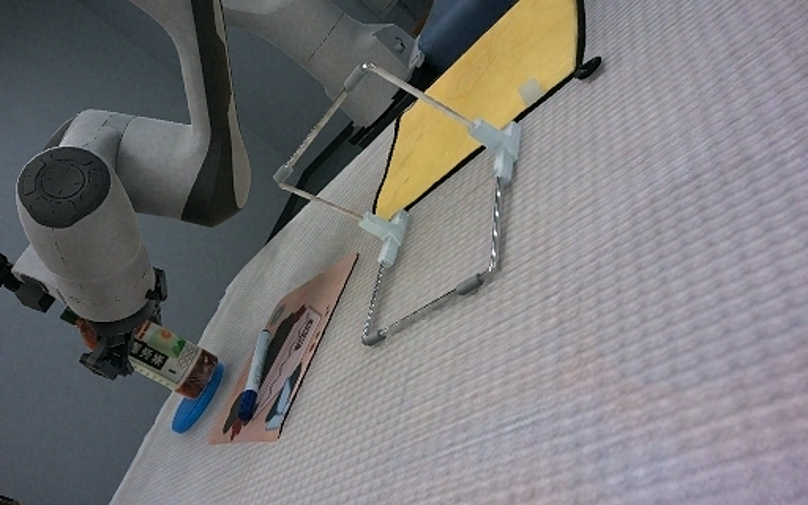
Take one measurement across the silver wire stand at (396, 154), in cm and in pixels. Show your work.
Real span ≈ 17.0 cm
Endpoints: (352, 72), (471, 291)
Span in the image = √((471 − 352)² + (291 − 72)²) = 249 px
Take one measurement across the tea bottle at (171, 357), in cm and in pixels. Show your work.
Real span ≈ 6.1 cm
Endpoints: (159, 382), (182, 337)
Span in the image = √((182 − 159)² + (382 − 337)²) = 51 px
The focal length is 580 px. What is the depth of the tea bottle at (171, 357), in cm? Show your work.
Depth = focal length × real span / span in the image = 580 × 6.1 / 51 = 69.4 cm
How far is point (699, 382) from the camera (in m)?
0.21
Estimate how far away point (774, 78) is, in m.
0.28
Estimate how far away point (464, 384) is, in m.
0.33
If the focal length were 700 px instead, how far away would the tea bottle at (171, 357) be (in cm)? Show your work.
Depth = focal length × real span / span in the image = 700 × 6.1 / 51 = 83.7 cm
